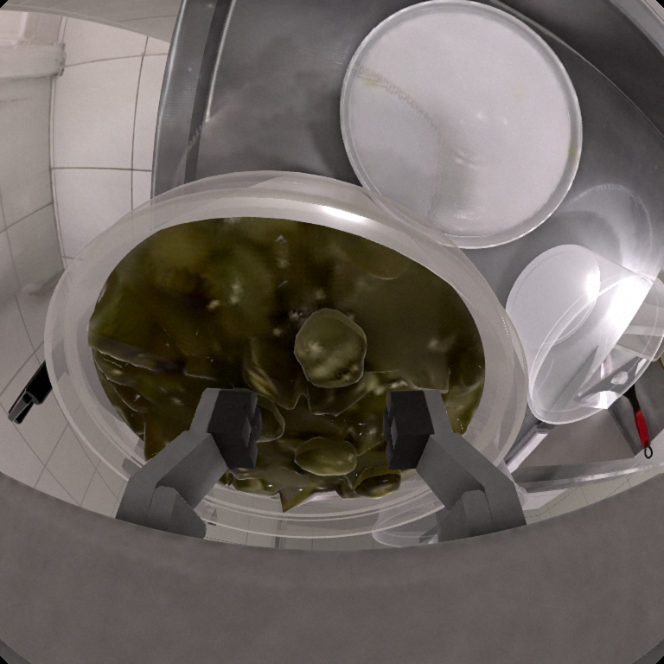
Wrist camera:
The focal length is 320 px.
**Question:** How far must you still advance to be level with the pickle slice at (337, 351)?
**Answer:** roughly 12mm

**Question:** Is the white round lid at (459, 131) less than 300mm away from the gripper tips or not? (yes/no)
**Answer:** yes

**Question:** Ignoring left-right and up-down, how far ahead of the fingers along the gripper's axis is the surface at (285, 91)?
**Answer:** roughly 171mm

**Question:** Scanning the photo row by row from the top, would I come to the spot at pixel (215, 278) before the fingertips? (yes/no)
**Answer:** yes

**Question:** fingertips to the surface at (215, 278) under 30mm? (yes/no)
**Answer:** no

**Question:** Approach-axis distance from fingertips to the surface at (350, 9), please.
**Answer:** roughly 172mm

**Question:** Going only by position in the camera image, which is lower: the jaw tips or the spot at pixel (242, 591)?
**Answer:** the spot at pixel (242, 591)

